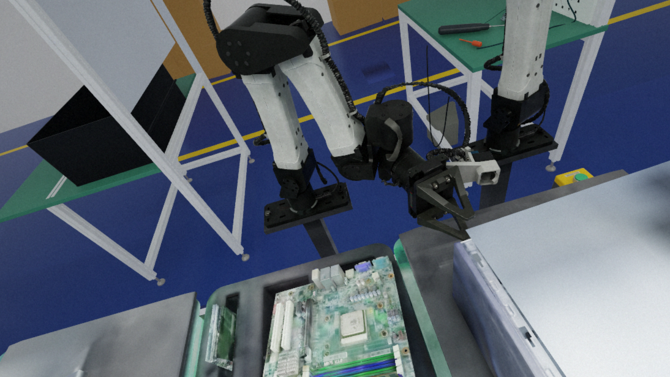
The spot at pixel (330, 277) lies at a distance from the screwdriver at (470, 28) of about 135.7 centimetres.
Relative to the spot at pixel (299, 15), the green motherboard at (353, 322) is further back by 6.9 centimetres.
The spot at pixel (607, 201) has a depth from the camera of 38.7 centimetres.
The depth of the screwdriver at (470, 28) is 139.2 centimetres.
